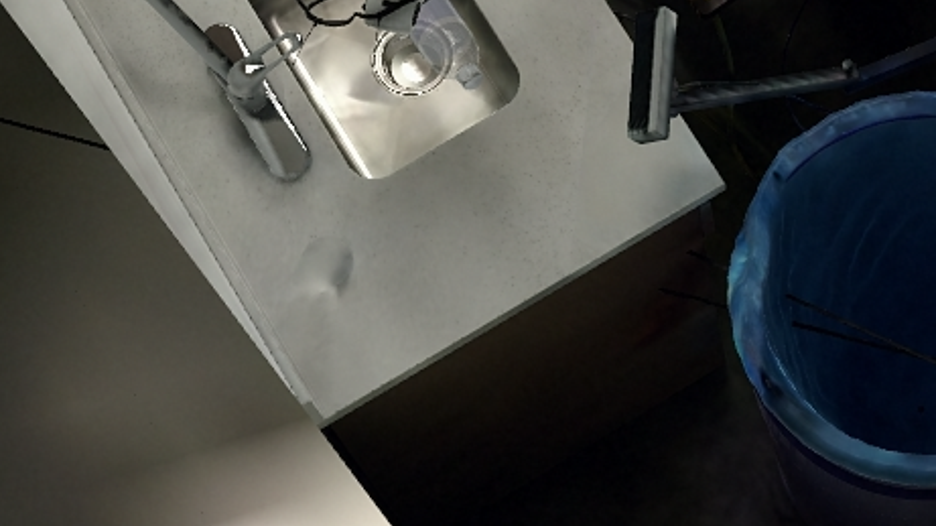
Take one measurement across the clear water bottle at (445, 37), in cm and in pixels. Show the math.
Actual size ≈ 7.1 cm
Endpoints: (422, 55), (466, 23)
Size in the image = √((466 - 422)² + (55 - 23)²) = 54 px
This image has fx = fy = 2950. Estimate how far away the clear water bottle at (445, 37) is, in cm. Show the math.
Distance from the camera = focal length × actual size / size in the image = 2950 × 7.1 / 54 = 387.9 cm
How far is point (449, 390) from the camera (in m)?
4.11
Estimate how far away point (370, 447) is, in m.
4.14
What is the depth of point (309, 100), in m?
4.18
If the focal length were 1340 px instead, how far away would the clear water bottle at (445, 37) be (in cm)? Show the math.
Distance from the camera = focal length × actual size / size in the image = 1340 × 7.1 / 54 = 176.2 cm
